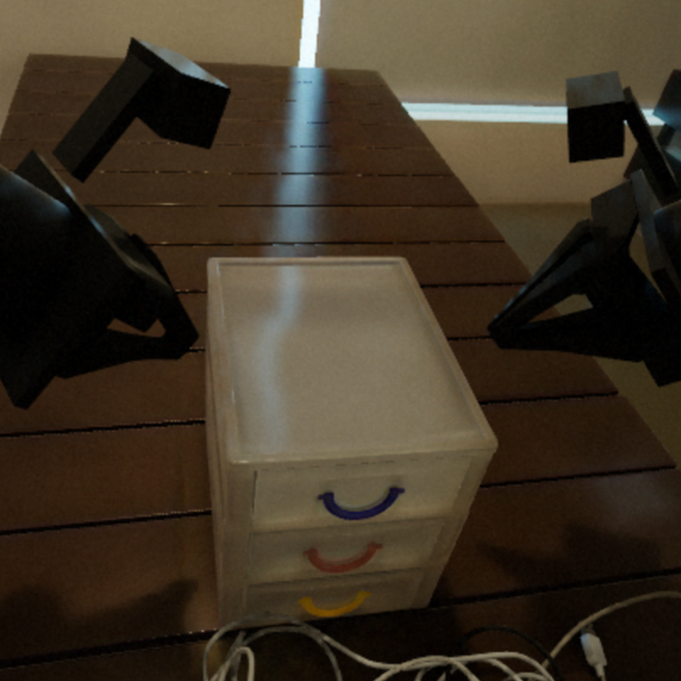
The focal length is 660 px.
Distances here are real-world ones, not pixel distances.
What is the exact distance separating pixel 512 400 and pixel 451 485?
0.883 feet

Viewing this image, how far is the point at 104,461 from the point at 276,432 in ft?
0.704

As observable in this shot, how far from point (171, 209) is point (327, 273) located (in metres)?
0.392

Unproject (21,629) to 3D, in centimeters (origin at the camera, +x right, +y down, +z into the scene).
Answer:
(-18.3, 16.5, 37.1)

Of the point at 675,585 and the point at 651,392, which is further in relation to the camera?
the point at 651,392

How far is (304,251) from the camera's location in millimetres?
718

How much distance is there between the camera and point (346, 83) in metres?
1.134

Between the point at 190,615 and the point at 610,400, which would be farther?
the point at 610,400

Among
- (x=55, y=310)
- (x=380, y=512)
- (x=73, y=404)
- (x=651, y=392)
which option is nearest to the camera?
(x=55, y=310)

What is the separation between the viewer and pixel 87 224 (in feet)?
0.809

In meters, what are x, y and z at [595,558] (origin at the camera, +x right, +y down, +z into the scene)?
(0.176, 0.151, 0.467)

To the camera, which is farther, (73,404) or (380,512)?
(73,404)

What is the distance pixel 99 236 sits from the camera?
0.241m

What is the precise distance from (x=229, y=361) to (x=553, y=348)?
179mm

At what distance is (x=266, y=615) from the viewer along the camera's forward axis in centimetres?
36.1

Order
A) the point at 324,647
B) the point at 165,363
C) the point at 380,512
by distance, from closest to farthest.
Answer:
the point at 380,512
the point at 324,647
the point at 165,363

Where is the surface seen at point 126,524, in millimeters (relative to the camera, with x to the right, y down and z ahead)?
(-142, 122, 432)

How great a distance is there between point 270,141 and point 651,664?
754 millimetres

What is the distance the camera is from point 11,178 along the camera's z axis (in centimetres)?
22.9

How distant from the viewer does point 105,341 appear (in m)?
0.299

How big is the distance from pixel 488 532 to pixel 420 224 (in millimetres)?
428

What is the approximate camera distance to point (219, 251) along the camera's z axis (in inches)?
27.37

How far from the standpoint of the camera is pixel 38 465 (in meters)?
0.458
